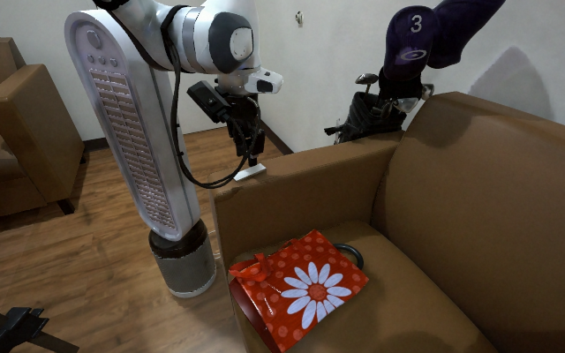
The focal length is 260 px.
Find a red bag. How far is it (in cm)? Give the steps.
Position in the image: (294, 275)
Edge pixels: (247, 318), (334, 246)
Apparent size = sqrt((334 - 247)^2 + (318 - 246)^2) = 113 px
Real size ≈ 28.9 cm
Distance from the camera = focal length * real size / apparent size = 260 * 28.9 / 113 = 66.5 cm
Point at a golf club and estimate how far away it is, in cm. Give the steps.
Position in the image: (413, 36)
Edge pixels: (398, 96), (415, 5)
Apparent size = sqrt((415 - 398)^2 + (96 - 5)^2) = 93 px
Real size ≈ 21.2 cm
Distance from the camera = focal length * real size / apparent size = 260 * 21.2 / 93 = 59.3 cm
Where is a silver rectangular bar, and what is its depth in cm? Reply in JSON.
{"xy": [257, 169], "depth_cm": 67.8}
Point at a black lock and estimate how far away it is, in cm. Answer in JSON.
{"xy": [350, 248], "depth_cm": 76.1}
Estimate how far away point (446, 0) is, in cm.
53.7
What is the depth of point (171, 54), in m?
0.387
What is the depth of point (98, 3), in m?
0.341
